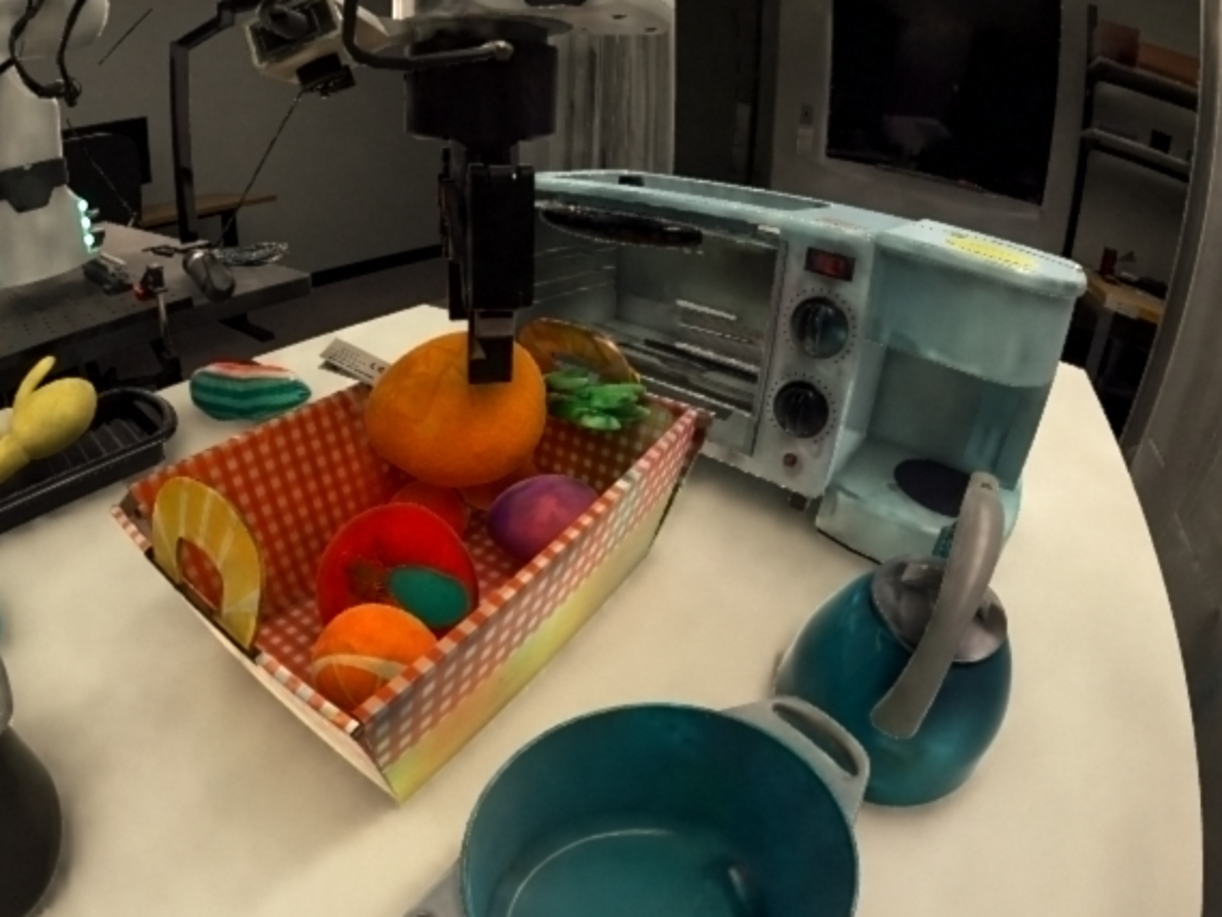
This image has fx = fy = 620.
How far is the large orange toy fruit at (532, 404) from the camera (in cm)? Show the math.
Actual size ~ 14.7 cm
Opposite edges: (365, 414), (637, 399)
Apparent size = sqrt((637 - 365)**2 + (414 - 399)**2) = 272 px
Depth = focal length * actual size / apparent size = 620 * 14.7 / 272 = 33.5 cm
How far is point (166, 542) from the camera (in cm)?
21.1
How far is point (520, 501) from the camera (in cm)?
33.0
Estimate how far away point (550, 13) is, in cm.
21.4
